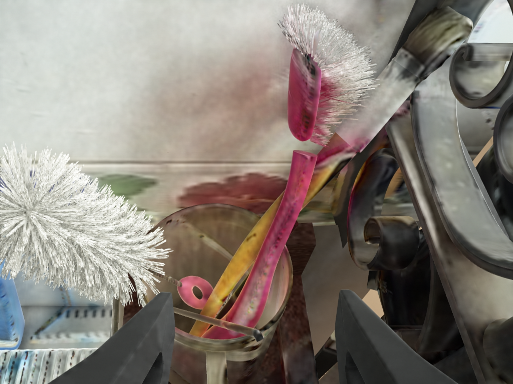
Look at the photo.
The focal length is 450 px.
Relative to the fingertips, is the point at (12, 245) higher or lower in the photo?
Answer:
The point at (12, 245) is higher in the photo.
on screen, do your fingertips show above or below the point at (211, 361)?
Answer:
In the picture, the fingertips are above the point at (211, 361).
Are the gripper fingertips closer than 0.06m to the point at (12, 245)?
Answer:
no
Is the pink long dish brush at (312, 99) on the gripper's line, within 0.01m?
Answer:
no
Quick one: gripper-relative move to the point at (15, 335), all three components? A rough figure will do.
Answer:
Head 0.18m to the left, 0.17m down and 0.15m forward.
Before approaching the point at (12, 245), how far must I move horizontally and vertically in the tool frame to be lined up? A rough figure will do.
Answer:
Aligning the claw with the point at (12, 245) in the end effector's frame takes 0.09m to the left and 0.02m down.
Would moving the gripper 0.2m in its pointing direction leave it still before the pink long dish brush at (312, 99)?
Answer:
no
